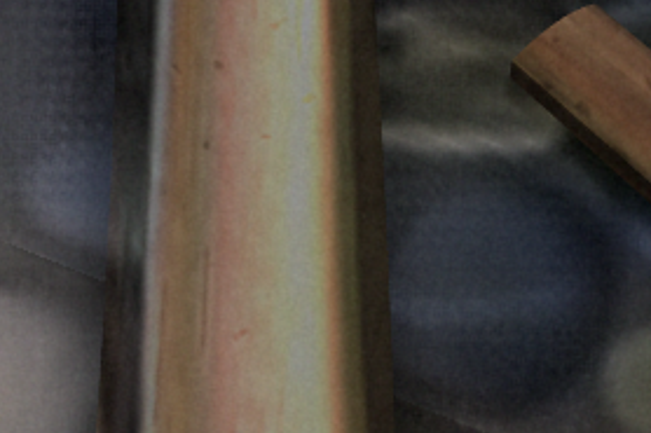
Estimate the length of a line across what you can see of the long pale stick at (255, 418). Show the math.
True span ≈ 4.0 cm
Endpoints: (96, 418), (393, 418)
Span in the image = 393 − 96 = 297 px
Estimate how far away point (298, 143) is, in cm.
20.6
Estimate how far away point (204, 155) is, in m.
0.203
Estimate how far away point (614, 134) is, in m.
0.205
